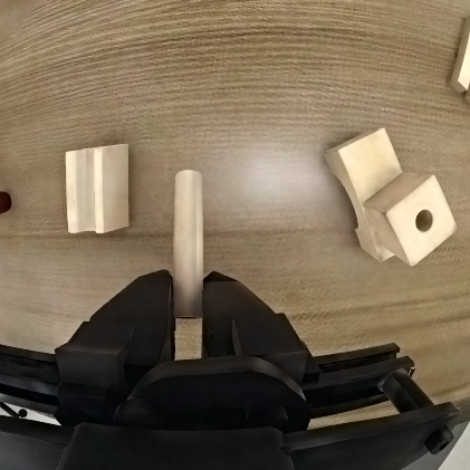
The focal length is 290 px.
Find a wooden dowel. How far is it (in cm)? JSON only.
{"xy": [182, 276], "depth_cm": 8.4}
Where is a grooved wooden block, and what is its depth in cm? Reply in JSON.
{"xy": [98, 181], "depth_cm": 14.8}
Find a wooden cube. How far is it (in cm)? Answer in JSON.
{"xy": [405, 216], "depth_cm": 9.8}
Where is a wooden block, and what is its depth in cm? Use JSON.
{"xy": [379, 168], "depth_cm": 12.3}
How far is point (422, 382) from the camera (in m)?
0.166
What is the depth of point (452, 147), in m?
0.135
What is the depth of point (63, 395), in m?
0.039
